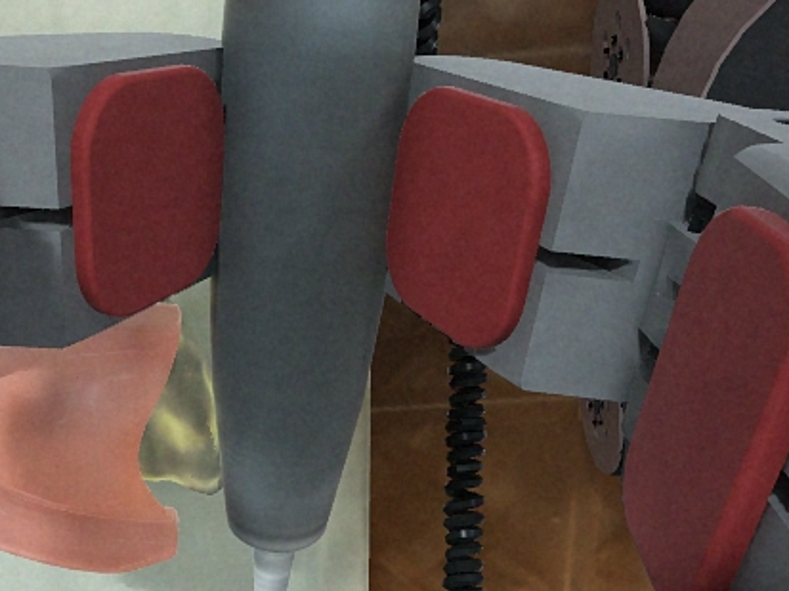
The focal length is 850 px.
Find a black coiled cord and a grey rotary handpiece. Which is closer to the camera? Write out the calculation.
Black coiled cord: pixel (461, 559), depth: about 28.6 cm
Grey rotary handpiece: pixel (277, 71), depth: about 11.4 cm
Comparison: 11.4 < 28.6
Answer: grey rotary handpiece
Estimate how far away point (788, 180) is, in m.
0.064
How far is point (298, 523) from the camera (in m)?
0.154
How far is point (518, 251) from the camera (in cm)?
10.1
